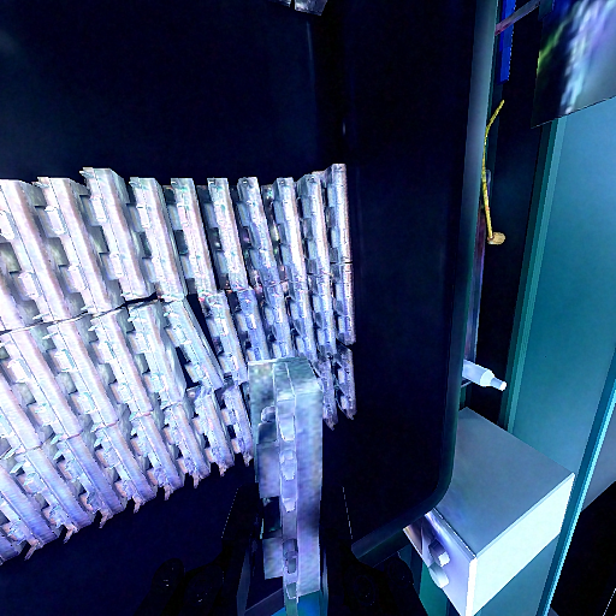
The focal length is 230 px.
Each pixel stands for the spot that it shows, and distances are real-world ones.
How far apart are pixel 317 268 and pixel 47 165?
0.207 m

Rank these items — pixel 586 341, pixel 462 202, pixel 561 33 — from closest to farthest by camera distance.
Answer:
pixel 462 202 → pixel 561 33 → pixel 586 341

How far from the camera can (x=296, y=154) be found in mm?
214

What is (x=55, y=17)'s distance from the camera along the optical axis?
14.4 cm

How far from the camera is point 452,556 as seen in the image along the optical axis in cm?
27.6

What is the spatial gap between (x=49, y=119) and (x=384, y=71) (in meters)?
0.228

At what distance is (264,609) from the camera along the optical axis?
150 millimetres

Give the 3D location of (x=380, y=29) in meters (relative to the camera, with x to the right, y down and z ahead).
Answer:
(0.049, -0.187, 0.155)

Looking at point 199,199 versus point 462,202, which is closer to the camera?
point 462,202

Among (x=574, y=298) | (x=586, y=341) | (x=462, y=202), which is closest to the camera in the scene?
(x=462, y=202)

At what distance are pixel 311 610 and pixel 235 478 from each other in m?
0.447

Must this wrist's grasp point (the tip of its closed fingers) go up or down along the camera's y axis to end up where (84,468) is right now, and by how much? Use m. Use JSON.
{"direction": "down", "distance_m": 0.058}

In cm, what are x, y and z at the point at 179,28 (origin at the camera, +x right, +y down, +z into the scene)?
(-9.3, -20.2, 16.6)

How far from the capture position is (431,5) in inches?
4.87

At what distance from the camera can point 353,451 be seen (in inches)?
9.44

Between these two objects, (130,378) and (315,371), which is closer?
(130,378)

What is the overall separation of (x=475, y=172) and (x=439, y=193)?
0.063 feet

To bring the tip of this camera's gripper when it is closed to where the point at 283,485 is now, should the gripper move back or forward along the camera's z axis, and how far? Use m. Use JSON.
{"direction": "back", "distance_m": 0.022}

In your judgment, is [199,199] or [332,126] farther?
[332,126]

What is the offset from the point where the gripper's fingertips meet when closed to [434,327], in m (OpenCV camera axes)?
(0.098, -0.058, 0.075)

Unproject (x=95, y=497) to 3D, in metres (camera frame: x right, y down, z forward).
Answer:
(-0.176, 0.157, 0.190)

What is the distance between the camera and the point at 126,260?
0.165 metres

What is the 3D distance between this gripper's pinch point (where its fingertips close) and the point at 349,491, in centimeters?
15.1

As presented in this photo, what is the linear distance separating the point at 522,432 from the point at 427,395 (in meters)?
0.493

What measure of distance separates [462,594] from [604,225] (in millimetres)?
612

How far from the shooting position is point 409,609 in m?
0.055

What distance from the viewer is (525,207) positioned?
323 mm
